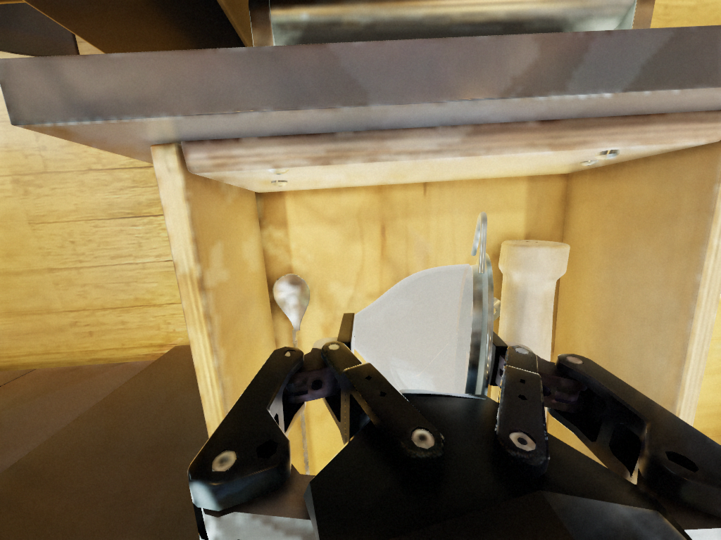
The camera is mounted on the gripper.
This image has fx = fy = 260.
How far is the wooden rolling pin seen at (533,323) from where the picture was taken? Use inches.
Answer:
7.4 in.
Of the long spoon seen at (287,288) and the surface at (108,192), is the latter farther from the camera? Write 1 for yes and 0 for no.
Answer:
1
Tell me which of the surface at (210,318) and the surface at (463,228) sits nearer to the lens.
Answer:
The surface at (210,318).
